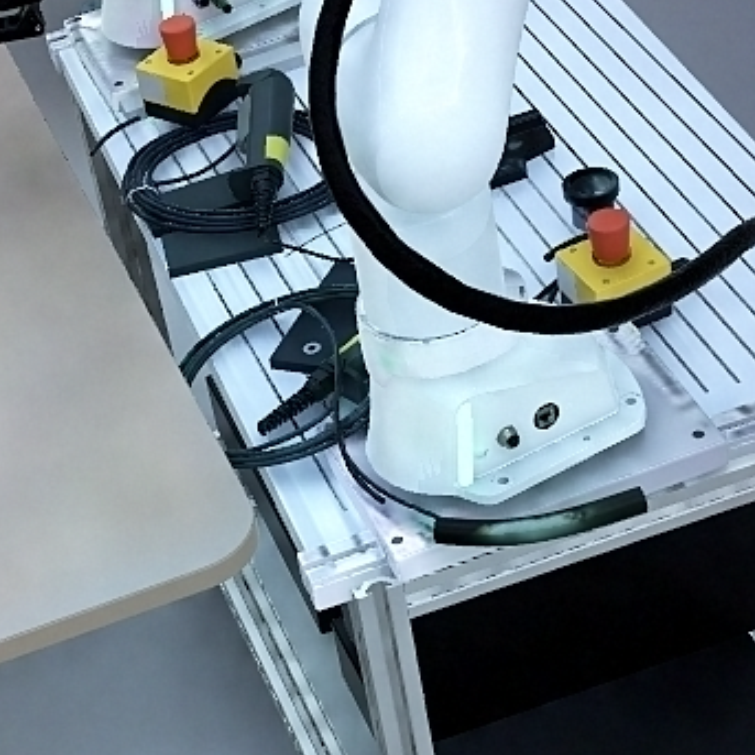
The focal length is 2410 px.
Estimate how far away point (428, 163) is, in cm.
163.8
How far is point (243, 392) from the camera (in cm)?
211.5
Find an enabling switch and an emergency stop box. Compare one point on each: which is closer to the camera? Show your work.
Enabling switch: pixel (309, 392), depth ~ 206.4 cm
Emergency stop box: pixel (183, 60), depth ~ 242.3 cm
Comparison: 206.4 < 242.3
Answer: enabling switch
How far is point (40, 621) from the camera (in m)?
1.689
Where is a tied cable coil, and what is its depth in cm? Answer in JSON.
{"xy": [221, 223], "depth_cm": 228.9}
